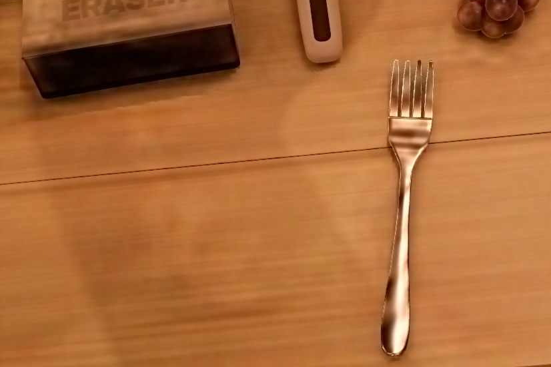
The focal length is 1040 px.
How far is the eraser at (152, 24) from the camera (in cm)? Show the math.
Actual size ≈ 12.9 cm
Endpoints: (22, 46), (233, 12)
Size in pixels = √((233 - 22)² + (46 - 12)²) = 214 px
Distance from the camera = focal length × actual size / size in pixels = 1040 × 12.9 / 214 = 62.7 cm
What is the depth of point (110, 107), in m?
0.650
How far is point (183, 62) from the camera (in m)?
0.647
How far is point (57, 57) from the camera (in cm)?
62.6
